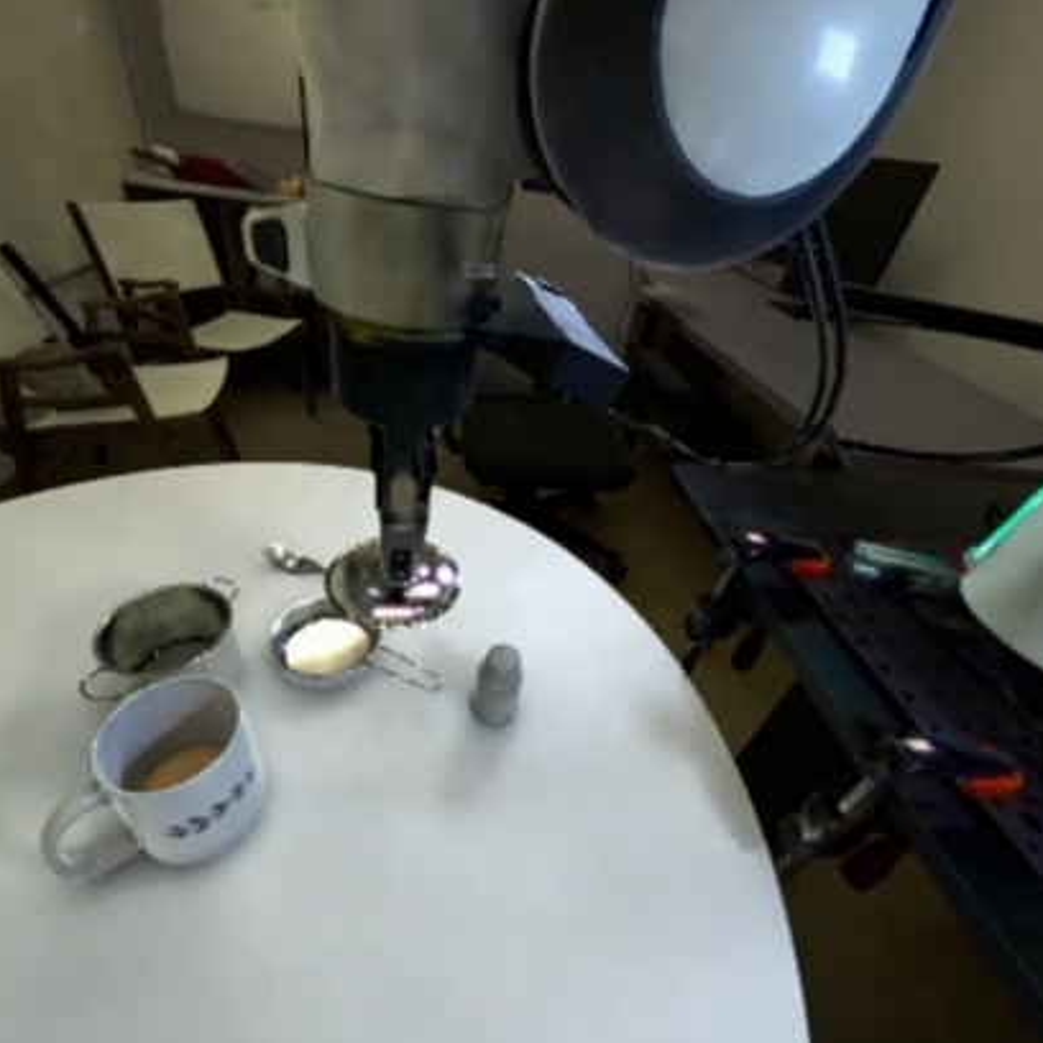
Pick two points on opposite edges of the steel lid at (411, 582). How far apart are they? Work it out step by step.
Real size ≈ 9.2 cm
Edges: (325, 582), (459, 582)
Apparent size = 459 − 325 = 134 px
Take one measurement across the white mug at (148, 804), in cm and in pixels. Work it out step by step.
Real size ≈ 10.7 cm
Edges: (118, 705), (166, 861)
Apparent size = √((166 − 118)² + (861 − 705)²) = 163 px
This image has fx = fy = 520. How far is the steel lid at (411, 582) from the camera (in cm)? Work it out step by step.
Depth = focal length × real size / apparent size = 520 × 9.2 / 134 = 35.7 cm
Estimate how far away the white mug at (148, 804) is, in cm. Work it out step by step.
Depth = focal length × real size / apparent size = 520 × 10.7 / 163 = 34.1 cm
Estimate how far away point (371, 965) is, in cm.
32.0
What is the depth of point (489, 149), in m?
0.20
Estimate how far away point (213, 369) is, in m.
1.71
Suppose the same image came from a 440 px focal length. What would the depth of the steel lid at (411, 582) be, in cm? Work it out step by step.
Depth = focal length × real size / apparent size = 440 × 9.2 / 134 = 30.2 cm
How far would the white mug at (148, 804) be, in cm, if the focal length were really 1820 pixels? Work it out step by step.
Depth = focal length × real size / apparent size = 1820 × 10.7 / 163 = 119.5 cm
